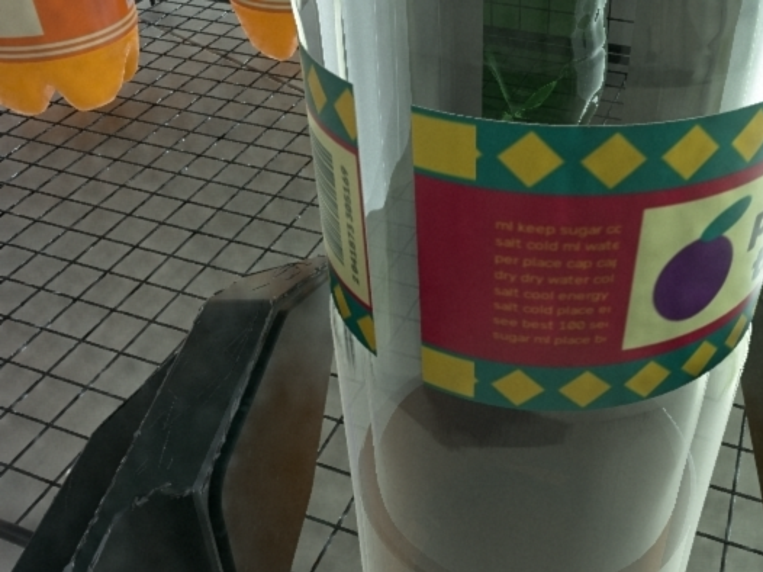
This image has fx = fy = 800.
Depth-wise, along the approach, the black wire rack at pixel (x=7, y=533) lies in front of the fingers by 0.012 meters.
In this image, the black wire rack at pixel (x=7, y=533) sits on the gripper's left.
